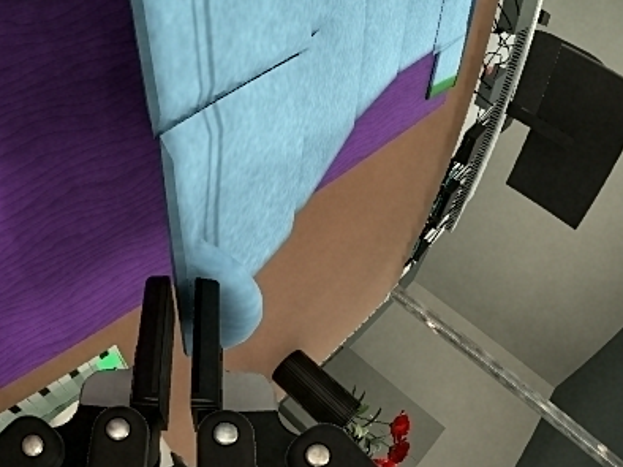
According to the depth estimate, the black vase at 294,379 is 35.4 inches from the camera.
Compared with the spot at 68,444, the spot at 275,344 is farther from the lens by 29.2 inches.
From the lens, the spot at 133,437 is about 2.9 inches away.
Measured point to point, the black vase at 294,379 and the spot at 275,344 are 5.5 inches apart.
